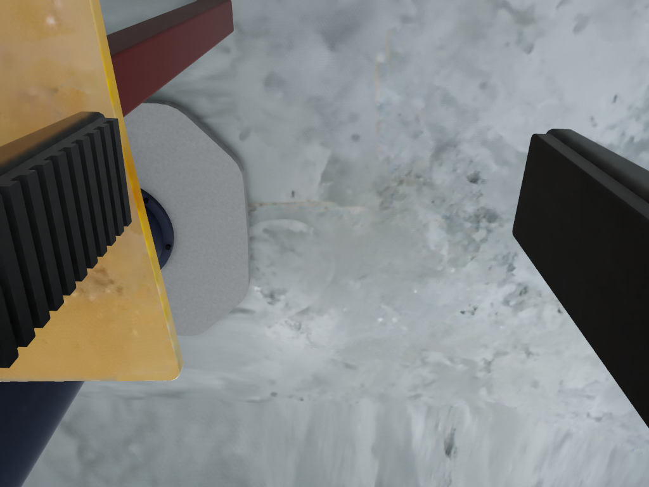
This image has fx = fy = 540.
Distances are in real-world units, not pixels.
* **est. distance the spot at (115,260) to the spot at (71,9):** 3.6 inches
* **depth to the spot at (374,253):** 42.1 inches
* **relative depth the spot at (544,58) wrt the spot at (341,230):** -6.5 inches
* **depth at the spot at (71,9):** 6.7 inches
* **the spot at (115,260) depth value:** 8.4 inches
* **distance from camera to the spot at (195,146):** 37.1 inches
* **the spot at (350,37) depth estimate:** 34.5 inches
